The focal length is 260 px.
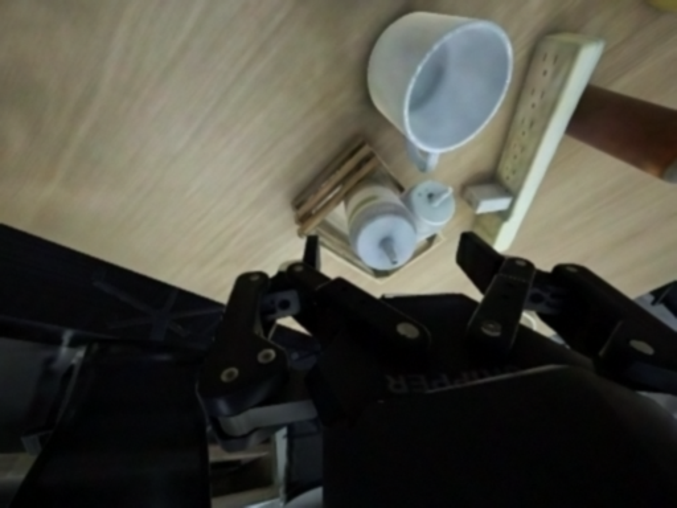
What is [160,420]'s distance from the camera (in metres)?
0.817

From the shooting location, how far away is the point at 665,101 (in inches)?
13.36

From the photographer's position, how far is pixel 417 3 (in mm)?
207

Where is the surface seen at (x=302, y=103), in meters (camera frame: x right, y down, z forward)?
(-0.033, -0.137, 0.237)

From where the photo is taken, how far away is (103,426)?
0.745 m

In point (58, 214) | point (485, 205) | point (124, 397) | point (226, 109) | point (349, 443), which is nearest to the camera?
point (349, 443)

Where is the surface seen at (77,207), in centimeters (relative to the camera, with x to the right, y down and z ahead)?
(-25.4, -4.6, 25.2)

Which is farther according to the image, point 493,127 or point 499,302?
point 493,127

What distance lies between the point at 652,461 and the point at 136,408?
1118 millimetres

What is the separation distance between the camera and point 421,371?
0.232ft

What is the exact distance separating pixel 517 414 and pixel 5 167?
1.195 feet

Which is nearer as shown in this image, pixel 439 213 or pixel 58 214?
pixel 439 213

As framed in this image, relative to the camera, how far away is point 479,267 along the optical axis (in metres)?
0.139

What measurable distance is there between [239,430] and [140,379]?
1080 millimetres

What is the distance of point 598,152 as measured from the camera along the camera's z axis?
37.6 cm

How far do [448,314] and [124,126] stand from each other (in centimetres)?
28.1

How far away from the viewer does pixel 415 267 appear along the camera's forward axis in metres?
0.470
